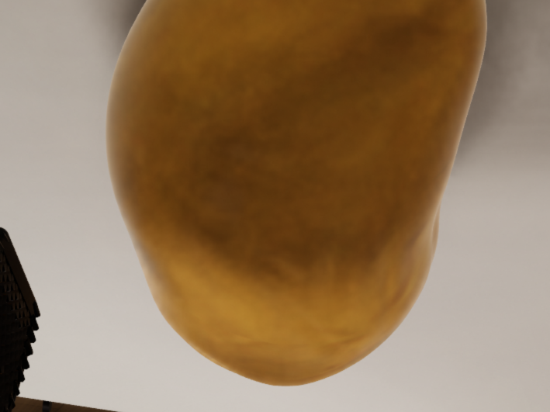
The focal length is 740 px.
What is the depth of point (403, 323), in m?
0.27
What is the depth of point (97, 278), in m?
0.23
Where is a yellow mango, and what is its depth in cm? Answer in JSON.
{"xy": [236, 161], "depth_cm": 9.3}
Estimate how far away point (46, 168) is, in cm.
18.2
